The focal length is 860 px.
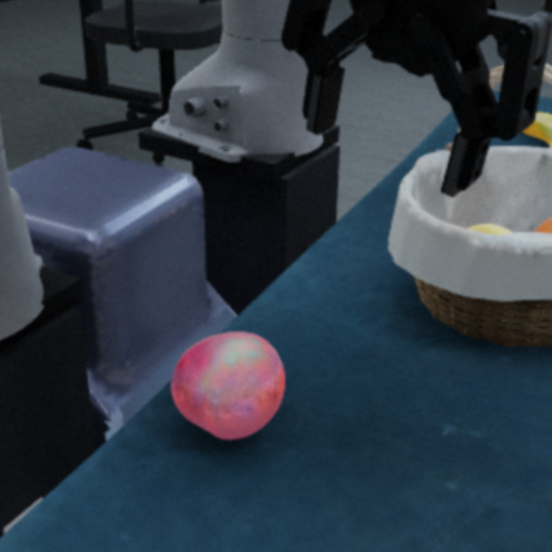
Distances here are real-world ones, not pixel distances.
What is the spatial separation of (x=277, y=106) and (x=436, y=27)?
62.0cm

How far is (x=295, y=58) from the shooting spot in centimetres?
101.6

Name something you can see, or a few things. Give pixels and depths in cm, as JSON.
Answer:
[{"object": "pink peach", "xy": [234, 367], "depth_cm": 56.9}, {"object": "basket", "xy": [479, 271], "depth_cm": 65.0}]

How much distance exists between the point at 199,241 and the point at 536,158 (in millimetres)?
387

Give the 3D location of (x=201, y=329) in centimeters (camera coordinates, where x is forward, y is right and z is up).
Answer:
(102.3, -8.8, -6.3)

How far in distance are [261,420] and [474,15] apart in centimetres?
29.9

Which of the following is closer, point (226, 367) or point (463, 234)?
point (226, 367)

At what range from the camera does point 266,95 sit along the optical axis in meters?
1.020

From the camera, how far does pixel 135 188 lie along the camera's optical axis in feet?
3.027

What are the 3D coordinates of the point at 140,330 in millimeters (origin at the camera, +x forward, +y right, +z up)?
(920, -144, -58)

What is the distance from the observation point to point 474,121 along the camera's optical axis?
1.420 ft

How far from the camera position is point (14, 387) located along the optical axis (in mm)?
715

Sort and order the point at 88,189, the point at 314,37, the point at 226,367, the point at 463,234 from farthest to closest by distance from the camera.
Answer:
the point at 88,189 → the point at 463,234 → the point at 226,367 → the point at 314,37

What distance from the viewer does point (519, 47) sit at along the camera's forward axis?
0.401m

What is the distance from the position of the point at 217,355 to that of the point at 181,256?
1.301 feet

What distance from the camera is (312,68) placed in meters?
0.482

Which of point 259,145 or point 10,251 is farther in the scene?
point 259,145

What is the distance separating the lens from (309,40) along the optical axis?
481mm
